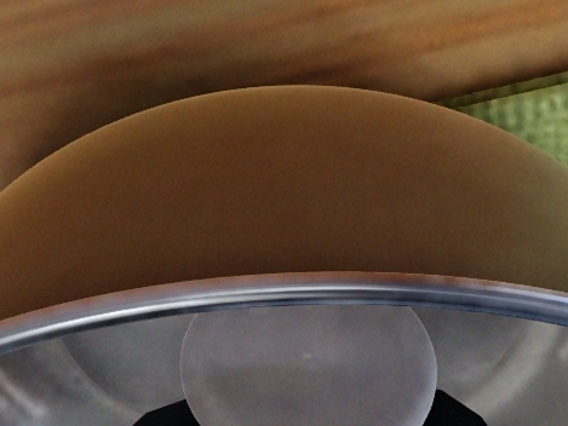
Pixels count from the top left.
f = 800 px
Is the gap between the camera and the spot at (x=0, y=101) smaller than 7 cm? -> no
What is the distance between the camera and the spot at (x=403, y=374), in cm? Just the number. -> 9.4
Can you tell how far the spot at (x=47, y=358) is from the camera, in cm? Just the number. -> 13.3
Is the gap between the camera and the spot at (x=531, y=127) smaller than 20 cm? -> yes
How far does the camera sit from the spot at (x=253, y=340), in cm? Just the number. -> 9.7
I'm trying to figure out if the spot at (x=277, y=11) or the spot at (x=487, y=360) is closer to the camera. Which? -> spot at (x=277, y=11)
how far the spot at (x=531, y=127) from the spot at (x=0, y=101)
Measure in cm. Just the number. -> 7.0
